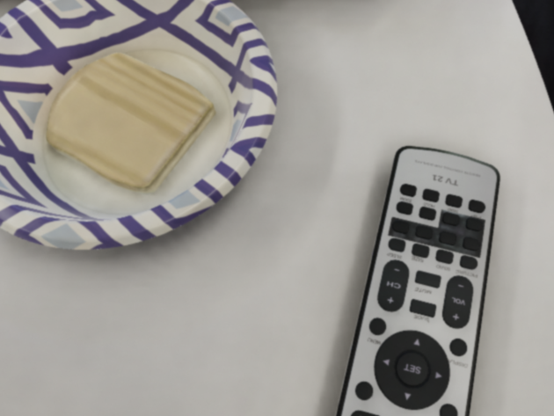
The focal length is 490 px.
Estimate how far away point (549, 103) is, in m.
0.264
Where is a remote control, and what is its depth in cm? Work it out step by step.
Location: (445, 208)
Opposite edges: (358, 315), (479, 342)
Size in the image = sqrt((479 - 358)^2 + (342 - 315)^2) = 124 px
Real size: about 5.0 cm
Depth = focal length * real size / size in the image = 490 * 5.0 / 124 = 19.8 cm
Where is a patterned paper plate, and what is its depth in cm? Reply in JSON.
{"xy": [215, 34], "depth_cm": 25.3}
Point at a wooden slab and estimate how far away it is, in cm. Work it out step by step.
Location: (127, 132)
Opposite edges: (95, 173), (157, 68)
Size in the image = sqrt((157 - 95)^2 + (173 - 68)^2) = 122 px
Real size: about 6.5 cm
Depth = focal length * real size / size in the image = 490 * 6.5 / 122 = 26.1 cm
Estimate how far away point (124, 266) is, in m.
0.232
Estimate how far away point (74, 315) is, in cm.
22.3
